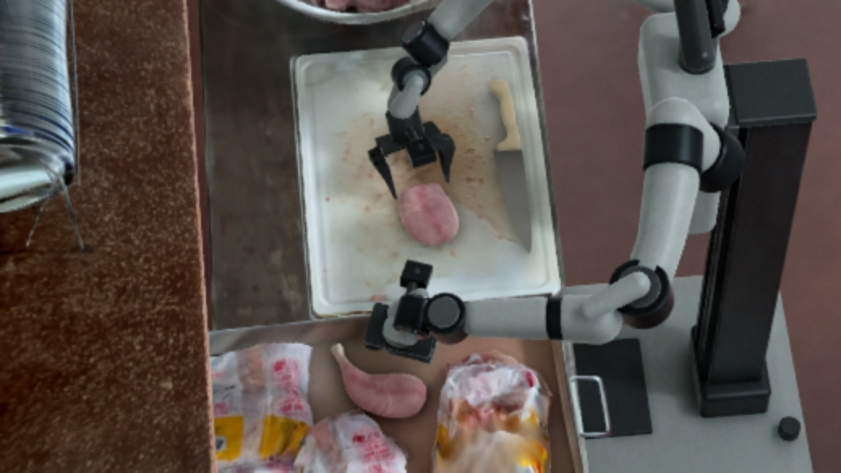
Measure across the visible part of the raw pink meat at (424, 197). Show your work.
True span ≈ 7.8 cm
Opposite edges: (398, 205), (443, 192)
Apparent span = √((443 − 398)² + (205 − 192)²) = 47 px
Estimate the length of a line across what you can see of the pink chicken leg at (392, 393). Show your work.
True span ≈ 14.1 cm
Opposite edges: (341, 372), (421, 406)
Apparent span = √((421 − 341)² + (406 − 372)²) = 87 px
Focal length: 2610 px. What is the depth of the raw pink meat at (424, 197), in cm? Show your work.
Depth = focal length × true span / apparent span = 2610 × 7.8 / 47 = 433.1 cm
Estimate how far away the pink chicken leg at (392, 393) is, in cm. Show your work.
Depth = focal length × true span / apparent span = 2610 × 14.1 / 87 = 423.0 cm
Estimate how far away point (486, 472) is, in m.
4.024
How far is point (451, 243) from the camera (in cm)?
431.8
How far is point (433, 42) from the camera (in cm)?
424.7
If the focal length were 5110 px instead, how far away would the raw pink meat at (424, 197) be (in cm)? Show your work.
Depth = focal length × true span / apparent span = 5110 × 7.8 / 47 = 848.0 cm
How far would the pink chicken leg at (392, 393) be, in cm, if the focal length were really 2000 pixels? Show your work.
Depth = focal length × true span / apparent span = 2000 × 14.1 / 87 = 324.1 cm
